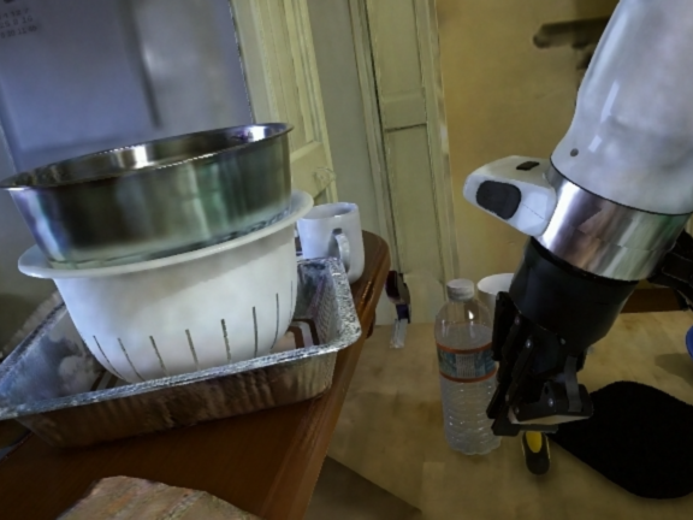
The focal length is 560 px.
[INFO] nearest pick (the foil tray at column 25, row 380, the spot at column 639, row 173): the spot at column 639, row 173
[INFO] nearest pick (the spot at column 439, row 99, the spot at column 122, row 200): the spot at column 122, row 200
[INFO] nearest pick (the spot at column 153, row 260, the spot at column 375, row 380): the spot at column 153, row 260
[INFO] viewer distance to the spot at column 522, row 374: 41.7 cm
